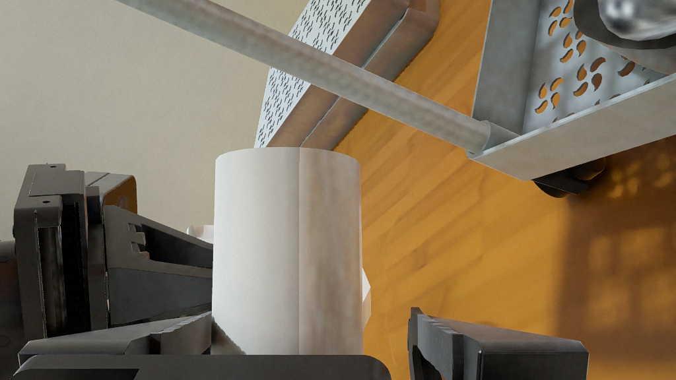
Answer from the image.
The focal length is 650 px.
[request] Please tell me the depth of the spot at (131, 350) as seen from the camera. Answer in a sentence.
[reply] The z-distance from the camera to the spot at (131, 350) is 12.8 cm.
[request] Of the spot at (656, 14) and the tube at (315, 68), which lies nearer to the camera? Answer in a sentence.
[reply] Comparing how far the spot at (656, 14) and the tube at (315, 68) are from the camera, the nearer is the spot at (656, 14).
[request] How far does the spot at (380, 294) lie from the point of view of this shot? Answer in a sentence.
[reply] Relative to the camera, the spot at (380, 294) sits at a depth of 54.3 cm.
[request] Quick one: depth of the spot at (398, 264)? Answer in a sentence.
[reply] From the viewpoint of this photo, the spot at (398, 264) is 53.2 cm away.
